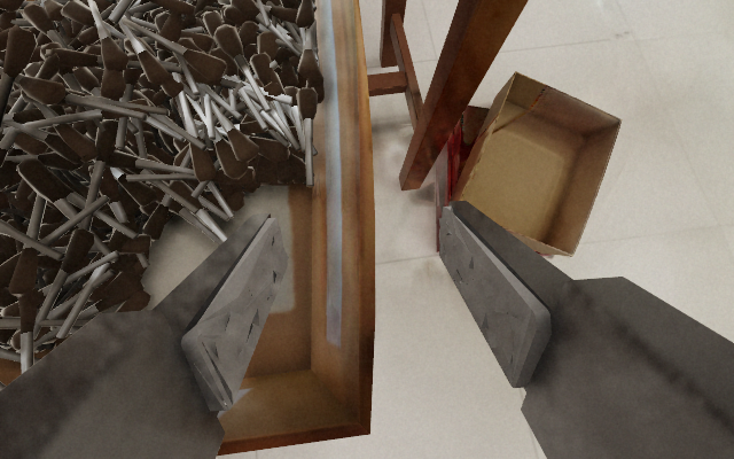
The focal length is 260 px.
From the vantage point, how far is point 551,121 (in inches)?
24.52

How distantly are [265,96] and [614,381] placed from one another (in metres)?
0.12

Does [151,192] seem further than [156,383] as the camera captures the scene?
Yes

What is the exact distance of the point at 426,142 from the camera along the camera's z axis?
49.3 cm

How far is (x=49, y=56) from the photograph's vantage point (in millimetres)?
91

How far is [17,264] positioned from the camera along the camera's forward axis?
88 millimetres

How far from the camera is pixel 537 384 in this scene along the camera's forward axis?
37 mm

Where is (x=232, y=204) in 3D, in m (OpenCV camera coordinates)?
(-0.058, -0.011, 0.113)

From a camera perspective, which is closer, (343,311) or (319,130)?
(343,311)

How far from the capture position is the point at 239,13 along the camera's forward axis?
12.1cm

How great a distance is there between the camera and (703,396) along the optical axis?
1.9 centimetres

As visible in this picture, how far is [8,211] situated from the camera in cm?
11.1

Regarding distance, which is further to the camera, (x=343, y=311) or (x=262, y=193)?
(x=262, y=193)

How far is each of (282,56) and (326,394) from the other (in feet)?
0.48

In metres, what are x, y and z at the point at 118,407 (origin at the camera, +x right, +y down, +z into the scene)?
(-0.023, 0.016, 0.024)

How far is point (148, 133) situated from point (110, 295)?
0.07 m

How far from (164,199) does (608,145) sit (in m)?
0.76
